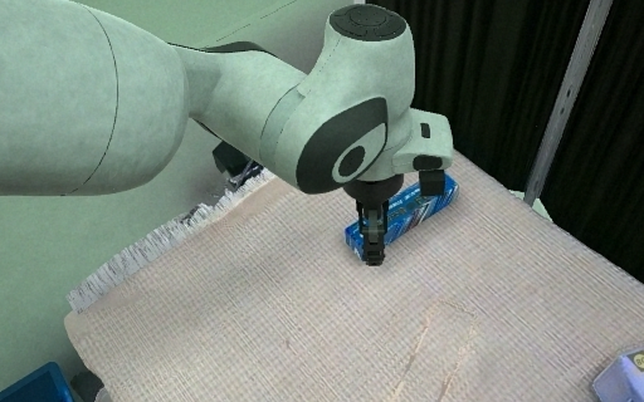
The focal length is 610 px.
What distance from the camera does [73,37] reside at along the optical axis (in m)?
0.30

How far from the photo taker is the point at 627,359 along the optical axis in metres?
0.77

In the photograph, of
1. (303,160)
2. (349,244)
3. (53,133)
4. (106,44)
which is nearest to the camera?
(53,133)

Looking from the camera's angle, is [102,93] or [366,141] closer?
[102,93]

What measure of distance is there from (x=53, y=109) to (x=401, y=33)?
33.0 cm

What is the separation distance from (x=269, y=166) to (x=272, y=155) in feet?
0.06

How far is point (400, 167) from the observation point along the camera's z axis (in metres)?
0.64

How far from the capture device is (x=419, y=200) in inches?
39.87

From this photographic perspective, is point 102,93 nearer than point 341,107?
Yes

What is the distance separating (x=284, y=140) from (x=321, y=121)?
0.04 meters

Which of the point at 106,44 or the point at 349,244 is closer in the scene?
the point at 106,44

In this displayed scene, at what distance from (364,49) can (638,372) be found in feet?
1.81

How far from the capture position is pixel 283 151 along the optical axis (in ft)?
1.71

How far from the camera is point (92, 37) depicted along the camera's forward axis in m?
0.31

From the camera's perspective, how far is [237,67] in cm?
55.2

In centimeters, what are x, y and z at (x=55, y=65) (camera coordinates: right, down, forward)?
(-12.5, -6.4, 28.6)

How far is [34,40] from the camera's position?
28.0 cm

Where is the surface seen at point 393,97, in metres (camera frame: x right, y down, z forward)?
(0.066, -0.096, 0.559)

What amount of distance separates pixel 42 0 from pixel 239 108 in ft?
0.83

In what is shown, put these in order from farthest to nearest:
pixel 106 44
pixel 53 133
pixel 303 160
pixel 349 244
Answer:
pixel 349 244 → pixel 303 160 → pixel 106 44 → pixel 53 133

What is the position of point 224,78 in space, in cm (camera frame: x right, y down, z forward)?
(-8.8, -11.1, 54.9)

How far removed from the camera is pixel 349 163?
0.54 m

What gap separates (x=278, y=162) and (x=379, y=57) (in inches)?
4.95
